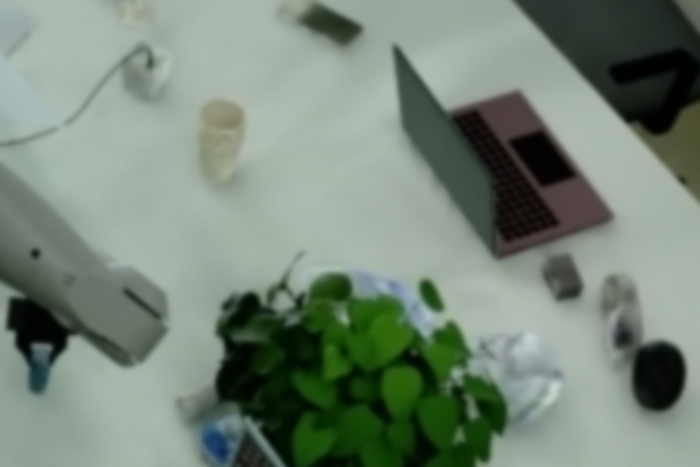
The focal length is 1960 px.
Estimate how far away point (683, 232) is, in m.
3.354
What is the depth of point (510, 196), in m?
3.305
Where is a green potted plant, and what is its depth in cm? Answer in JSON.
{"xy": [387, 394], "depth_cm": 270.1}
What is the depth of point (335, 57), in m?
3.456
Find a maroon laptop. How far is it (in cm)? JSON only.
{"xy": [501, 153], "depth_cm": 336.3}
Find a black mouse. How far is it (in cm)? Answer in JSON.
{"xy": [656, 387], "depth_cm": 303.5}
